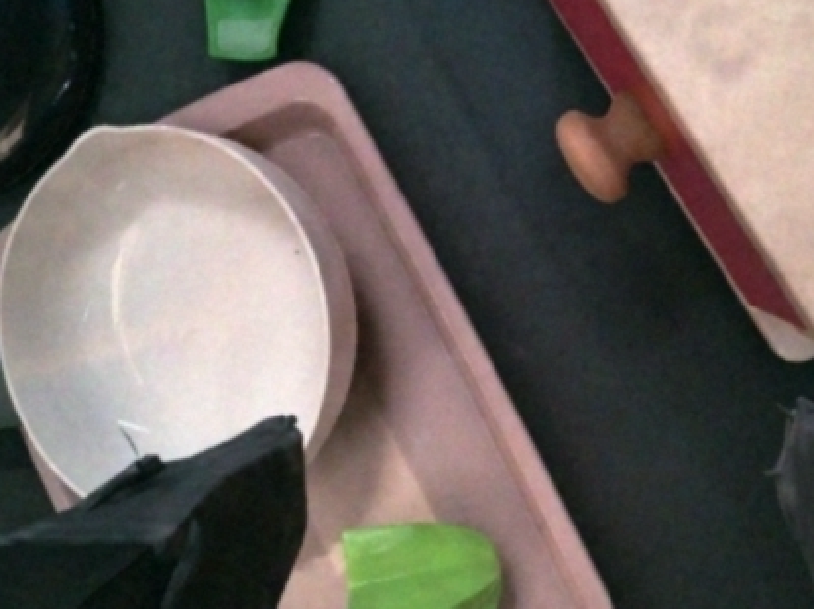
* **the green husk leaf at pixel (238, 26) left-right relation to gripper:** left
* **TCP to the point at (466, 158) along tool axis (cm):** 16
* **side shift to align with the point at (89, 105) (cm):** left by 15
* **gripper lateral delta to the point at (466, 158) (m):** left by 0.02
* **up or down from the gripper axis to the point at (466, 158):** down
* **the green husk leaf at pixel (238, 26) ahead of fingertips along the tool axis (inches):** 7
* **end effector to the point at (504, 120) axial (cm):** 17
